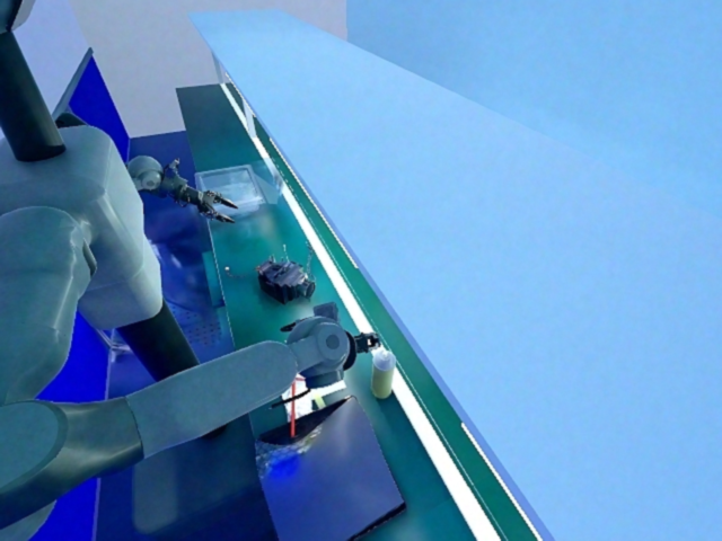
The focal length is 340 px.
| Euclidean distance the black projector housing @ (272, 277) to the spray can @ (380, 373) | 55.8 centimetres |
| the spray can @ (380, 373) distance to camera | 94.2 centimetres |
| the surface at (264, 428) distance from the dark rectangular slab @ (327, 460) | 21.5 centimetres |
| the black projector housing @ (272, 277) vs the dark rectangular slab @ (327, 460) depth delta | 39.8 centimetres |
